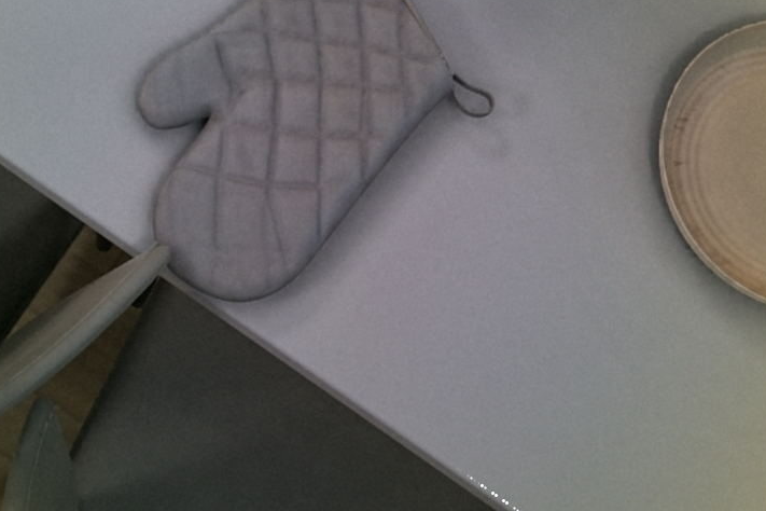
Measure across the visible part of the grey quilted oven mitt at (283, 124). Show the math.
Actual span ≈ 25.5 cm
Edge pixels: (153, 227), (421, 17)
Span in pixels = sqrt((421 - 153)^2 + (227 - 17)^2) = 340 px
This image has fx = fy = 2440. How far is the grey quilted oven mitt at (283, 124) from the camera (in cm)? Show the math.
Depth = focal length * actual span / span in pixels = 2440 * 25.5 / 340 = 183.0 cm
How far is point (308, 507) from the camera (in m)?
2.032
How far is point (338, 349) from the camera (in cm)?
173.0
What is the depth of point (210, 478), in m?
2.021
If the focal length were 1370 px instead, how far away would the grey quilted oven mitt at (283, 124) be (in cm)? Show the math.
Depth = focal length * actual span / span in pixels = 1370 * 25.5 / 340 = 102.8 cm
